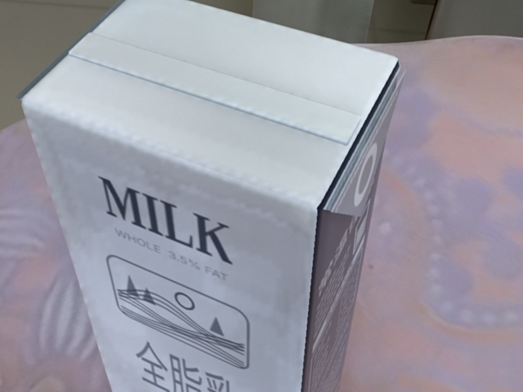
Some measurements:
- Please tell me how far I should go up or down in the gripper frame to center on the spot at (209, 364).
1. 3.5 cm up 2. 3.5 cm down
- 2
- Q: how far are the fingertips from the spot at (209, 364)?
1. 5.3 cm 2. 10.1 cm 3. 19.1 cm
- 1
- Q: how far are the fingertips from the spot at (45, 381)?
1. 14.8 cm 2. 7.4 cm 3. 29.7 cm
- 1
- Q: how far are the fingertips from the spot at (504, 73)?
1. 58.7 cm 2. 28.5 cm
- 2
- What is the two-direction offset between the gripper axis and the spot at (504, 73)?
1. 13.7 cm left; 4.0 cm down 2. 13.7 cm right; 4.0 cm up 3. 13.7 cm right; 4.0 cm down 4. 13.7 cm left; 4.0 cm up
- 3
